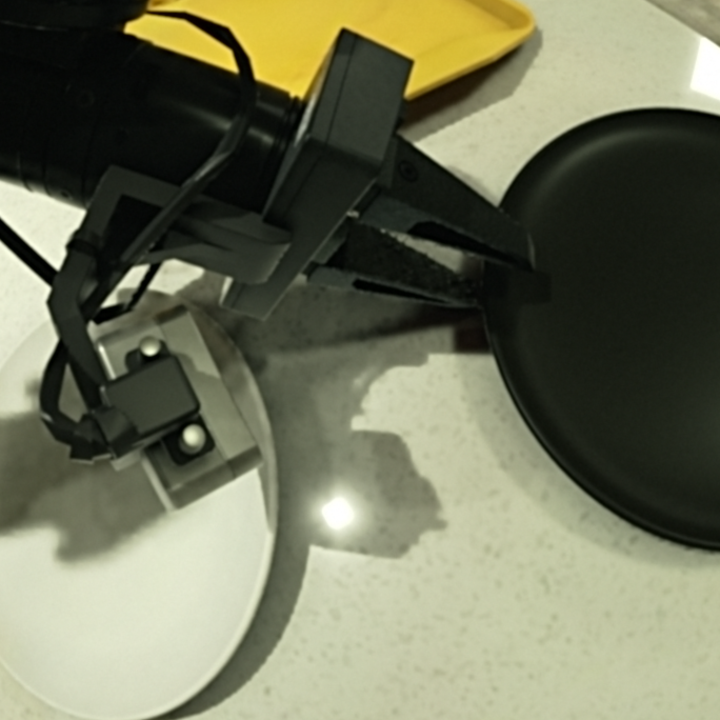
Depth comparison between point (245, 141) and point (95, 544): which is farther? Reply in plain English. Looks like point (95, 544).
Can you tell me whether point (208, 325) or point (170, 480) is closer to the camera? Reply in plain English. Point (170, 480) is nearer the lens.
Give me the depth of the black plate at (711, 241). Measure in m. Reply in plain English. Somewhere near 0.174 m.
How far away from the viewer does point (618, 459) sit? Measure in m. Reply in plain English. The depth is 0.153 m.
Point (701, 246) is how far from the camera? Measure in m. Reply in plain English. 0.174 m or so.
How far does point (577, 386) lie from the point of view of this shot? Measure in m. Reply in plain English. I'd estimate 0.168 m.
In three-dimensional space, how far apart are the black plate at (711, 241) and point (170, 480)? Measure in m. Reply in plain English. Close to 0.216 m.
